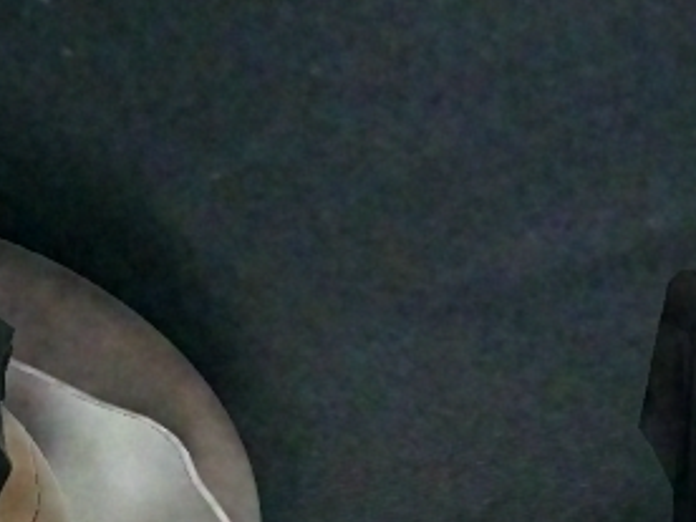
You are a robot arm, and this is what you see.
far object the point at (319, 329) vs the point at (659, 104)	point at (319, 329)
camera-to-point at (616, 263) distance (inches)	9.8
point-to-point distance the point at (268, 195)–the point at (616, 263) (inches)	1.9
the point at (205, 155)–the point at (319, 329) distance (inches)	1.5
depth of the point at (89, 36) (inches)	8.9
depth at the point at (205, 155) (inches)	9.5
the point at (586, 283) depth from viewpoint (inches)	10.0
dist the point at (659, 104) to the point at (89, 36) (inches)	2.9
